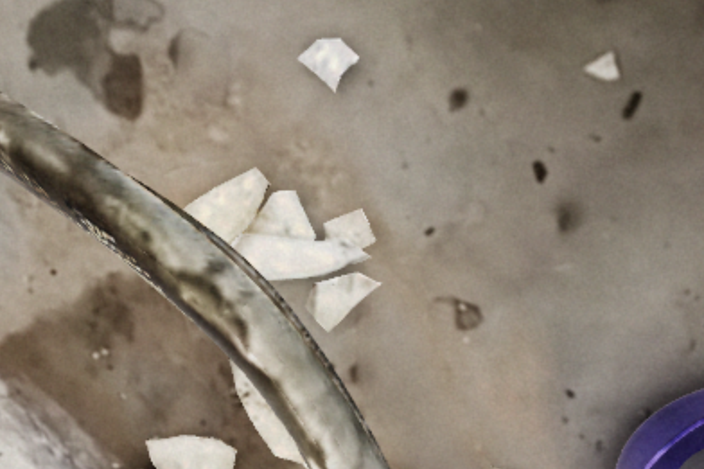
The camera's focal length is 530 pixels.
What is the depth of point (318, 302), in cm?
22.4
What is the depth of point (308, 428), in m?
0.071
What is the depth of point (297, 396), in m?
0.070
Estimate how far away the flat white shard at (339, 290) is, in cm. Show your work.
True span: about 2.7 cm
Edge pixels: (312, 315), (359, 273)
Span in pixels = sqrt((359 - 312)^2 + (315 - 273)^2) = 63 px
Depth = focal length * true span / span in pixels = 530 * 2.7 / 63 = 22.7 cm
